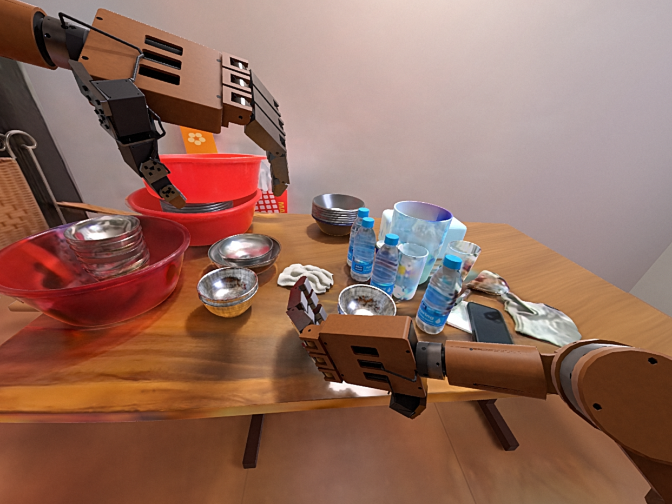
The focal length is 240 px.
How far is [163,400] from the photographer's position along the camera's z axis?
0.373 metres

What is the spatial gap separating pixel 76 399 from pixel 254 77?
0.543 m

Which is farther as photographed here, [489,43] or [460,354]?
[489,43]

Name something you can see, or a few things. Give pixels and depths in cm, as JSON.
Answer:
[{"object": "water bottle", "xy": [364, 236], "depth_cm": 61.5}, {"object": "steel dish", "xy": [335, 200], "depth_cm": 99.3}, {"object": "steel bowl", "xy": [221, 292], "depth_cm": 54.9}]

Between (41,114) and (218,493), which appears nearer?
(218,493)

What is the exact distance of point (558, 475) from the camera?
934 millimetres

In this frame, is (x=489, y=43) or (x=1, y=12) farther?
(x=489, y=43)

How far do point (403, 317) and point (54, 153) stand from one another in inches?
72.48

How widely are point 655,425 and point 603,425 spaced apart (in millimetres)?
25

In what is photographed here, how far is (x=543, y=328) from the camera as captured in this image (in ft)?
1.836

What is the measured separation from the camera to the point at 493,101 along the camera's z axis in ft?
4.174

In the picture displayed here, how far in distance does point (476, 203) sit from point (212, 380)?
169.1 centimetres

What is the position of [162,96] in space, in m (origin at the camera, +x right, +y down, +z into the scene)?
(-0.183, -0.164, 0.255)

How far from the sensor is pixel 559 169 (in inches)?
58.52

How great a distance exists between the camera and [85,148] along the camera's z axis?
4.063ft

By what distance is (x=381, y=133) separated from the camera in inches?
51.48

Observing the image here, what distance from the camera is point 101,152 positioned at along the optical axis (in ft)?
4.109

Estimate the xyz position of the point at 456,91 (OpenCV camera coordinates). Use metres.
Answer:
(0.622, -0.825, 1.236)
